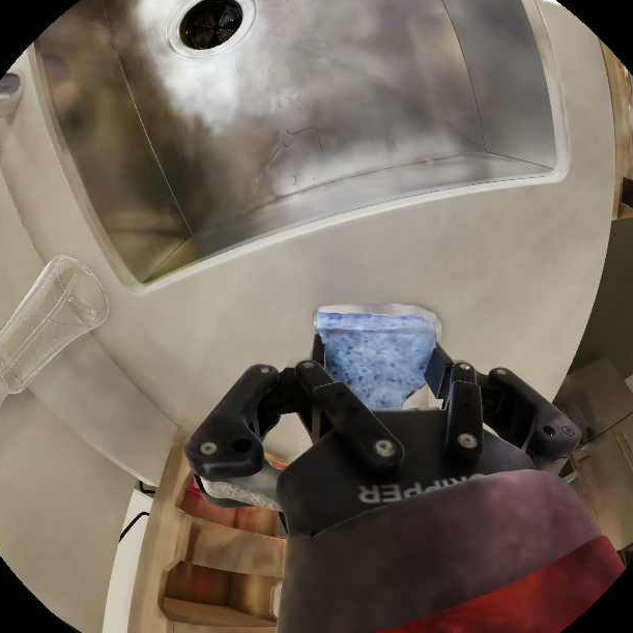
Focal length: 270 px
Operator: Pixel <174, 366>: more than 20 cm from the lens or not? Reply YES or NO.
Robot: YES.
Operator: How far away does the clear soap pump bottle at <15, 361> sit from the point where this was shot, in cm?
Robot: The depth is 11.0 cm.
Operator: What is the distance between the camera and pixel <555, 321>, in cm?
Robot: Around 23.2 cm.
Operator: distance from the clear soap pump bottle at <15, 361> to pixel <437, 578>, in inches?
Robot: Estimated: 9.9 in.
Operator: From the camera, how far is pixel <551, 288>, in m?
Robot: Close to 0.207 m.
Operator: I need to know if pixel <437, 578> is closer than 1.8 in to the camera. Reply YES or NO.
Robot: YES.
